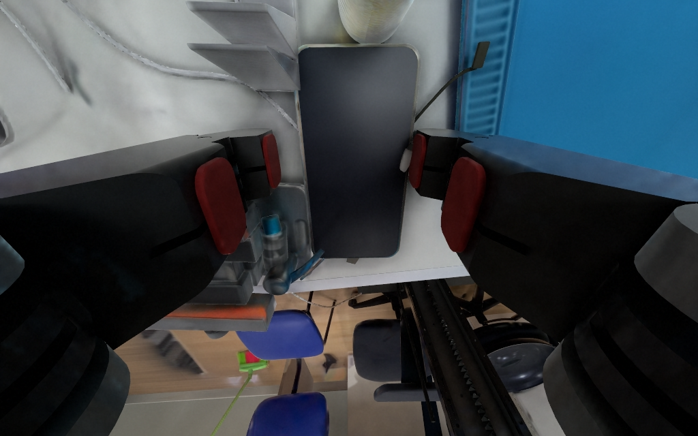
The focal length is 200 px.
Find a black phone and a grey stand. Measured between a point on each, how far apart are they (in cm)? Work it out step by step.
Black phone: pixel (347, 140), depth ≈ 15.2 cm
Grey stand: pixel (272, 35), depth ≈ 10.0 cm
Offset across the image ≈ 4.8 cm
Depth offset = 15.2 − 10.0 = 5.2 cm
Distance = √(offset across the image² + depth offset²) = √(4.8² + 5.2²) = 7.1 cm
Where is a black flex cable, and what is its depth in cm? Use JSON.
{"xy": [478, 57], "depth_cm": 11.6}
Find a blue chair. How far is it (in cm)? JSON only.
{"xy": [287, 414], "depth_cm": 101.9}
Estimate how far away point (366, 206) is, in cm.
17.6
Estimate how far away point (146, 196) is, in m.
0.050
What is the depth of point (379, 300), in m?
1.322
